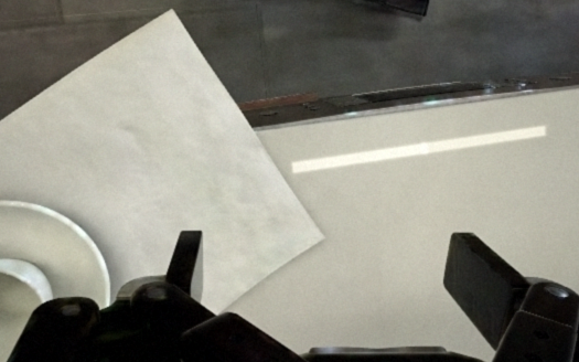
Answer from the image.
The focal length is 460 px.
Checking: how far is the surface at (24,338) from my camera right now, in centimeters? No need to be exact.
9
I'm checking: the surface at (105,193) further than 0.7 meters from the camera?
no
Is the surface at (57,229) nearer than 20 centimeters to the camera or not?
no
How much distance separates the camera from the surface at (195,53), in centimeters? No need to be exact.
30
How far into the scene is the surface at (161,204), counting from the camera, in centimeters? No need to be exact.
31
